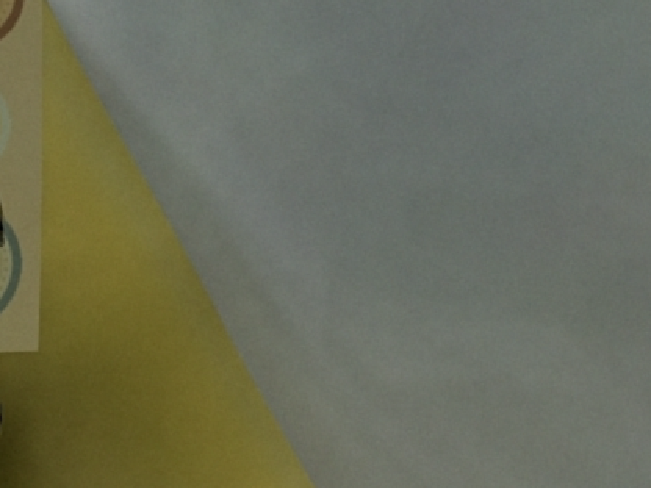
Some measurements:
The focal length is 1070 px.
1. What's the depth to the point at column 108, row 443, in centimetres? Number only.
22.2
2. Quick check: how far is the point at column 43, row 118 from the point at column 108, row 443, in centimetres? Number only.
6.8
3. Determine whether the point at column 127, row 415 is located at a distance greater than 16 cm from the camera.
Yes
4. Depth of the point at column 69, row 240 from the viewer, in centimetres? Number only.
22.1
5. Tell me the distance from the viewpoint to the point at column 171, row 293. In centimetres, please. Number only.
23.1
